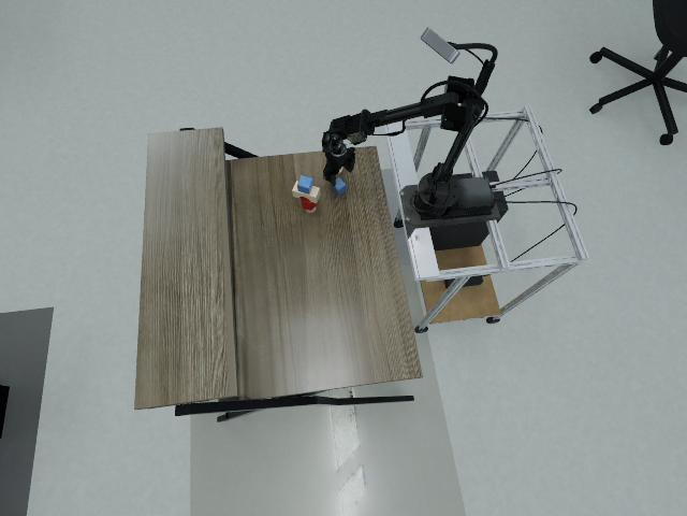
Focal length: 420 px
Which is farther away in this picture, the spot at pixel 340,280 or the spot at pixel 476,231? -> That would be the spot at pixel 476,231.
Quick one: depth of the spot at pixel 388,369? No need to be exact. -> Approximately 95 cm.
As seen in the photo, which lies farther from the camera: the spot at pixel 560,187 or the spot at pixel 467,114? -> The spot at pixel 560,187 sits farther back.
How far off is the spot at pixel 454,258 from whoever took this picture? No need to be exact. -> 165 cm.
